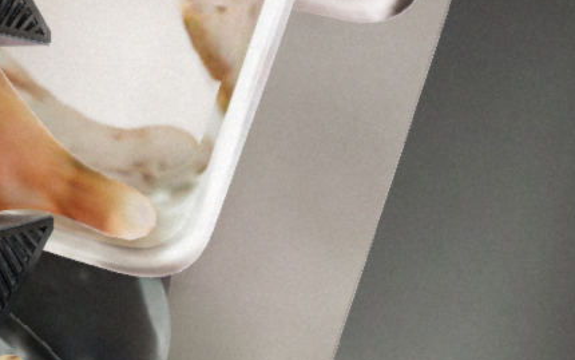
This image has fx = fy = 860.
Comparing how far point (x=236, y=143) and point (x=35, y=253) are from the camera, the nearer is point (x=35, y=253).
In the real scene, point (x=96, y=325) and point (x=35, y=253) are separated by 8 in, point to point.
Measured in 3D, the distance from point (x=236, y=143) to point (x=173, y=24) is 2 in.
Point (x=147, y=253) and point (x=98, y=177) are 2 in apart.
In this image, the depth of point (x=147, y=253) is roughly 10 in.
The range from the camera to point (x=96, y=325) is 15 in.
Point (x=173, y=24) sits 10 in from the camera.
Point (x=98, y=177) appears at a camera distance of 8 in.
